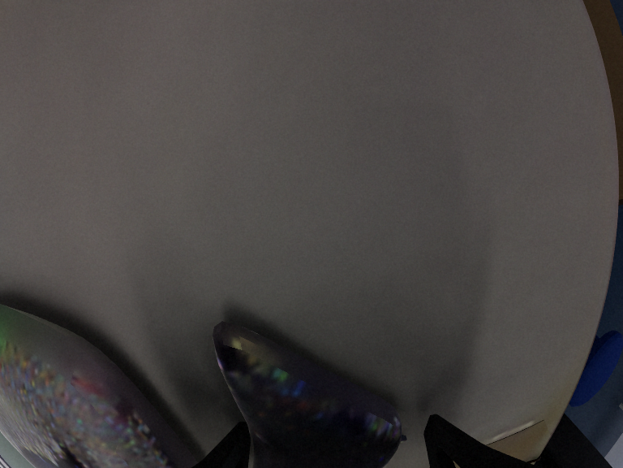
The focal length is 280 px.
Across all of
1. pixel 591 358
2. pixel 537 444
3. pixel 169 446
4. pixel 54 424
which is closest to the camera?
pixel 54 424

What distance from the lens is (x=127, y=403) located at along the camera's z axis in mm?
81

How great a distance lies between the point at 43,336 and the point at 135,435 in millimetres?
54

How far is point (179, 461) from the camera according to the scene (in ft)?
0.293

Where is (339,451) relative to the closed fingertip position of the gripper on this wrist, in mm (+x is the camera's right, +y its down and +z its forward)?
(-2, -8, -20)

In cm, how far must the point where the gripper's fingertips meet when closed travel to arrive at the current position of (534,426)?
15.1

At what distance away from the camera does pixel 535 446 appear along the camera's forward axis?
12.9 cm

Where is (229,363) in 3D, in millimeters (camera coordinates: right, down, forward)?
(-23, 37, 73)

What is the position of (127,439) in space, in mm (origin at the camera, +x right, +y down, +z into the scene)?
(-69, 78, 71)

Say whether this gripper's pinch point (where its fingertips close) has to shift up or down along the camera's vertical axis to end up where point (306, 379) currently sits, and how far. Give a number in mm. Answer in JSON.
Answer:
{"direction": "up", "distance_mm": 37}

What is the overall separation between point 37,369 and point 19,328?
2.2cm

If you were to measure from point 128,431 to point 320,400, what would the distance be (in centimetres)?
7.6

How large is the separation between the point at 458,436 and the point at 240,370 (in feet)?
0.264

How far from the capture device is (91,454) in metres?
0.060

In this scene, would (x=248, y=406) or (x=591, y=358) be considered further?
(x=591, y=358)

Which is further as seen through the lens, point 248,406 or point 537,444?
point 537,444

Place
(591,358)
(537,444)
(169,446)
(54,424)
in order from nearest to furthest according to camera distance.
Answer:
1. (54,424)
2. (169,446)
3. (537,444)
4. (591,358)

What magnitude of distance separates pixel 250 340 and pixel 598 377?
1224 millimetres

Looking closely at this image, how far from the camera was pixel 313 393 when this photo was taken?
0.080m

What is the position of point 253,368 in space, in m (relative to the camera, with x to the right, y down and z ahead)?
(-0.017, 0.039, 0.074)

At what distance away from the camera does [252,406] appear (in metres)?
0.072

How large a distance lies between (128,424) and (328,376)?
0.080 m

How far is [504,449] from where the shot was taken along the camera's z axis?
123 mm

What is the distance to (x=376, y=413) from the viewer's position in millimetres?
88

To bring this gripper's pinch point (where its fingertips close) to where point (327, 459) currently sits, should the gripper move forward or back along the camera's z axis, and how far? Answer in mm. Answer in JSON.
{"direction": "back", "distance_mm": 21}

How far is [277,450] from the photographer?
0.075m

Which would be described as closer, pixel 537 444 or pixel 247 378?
pixel 247 378
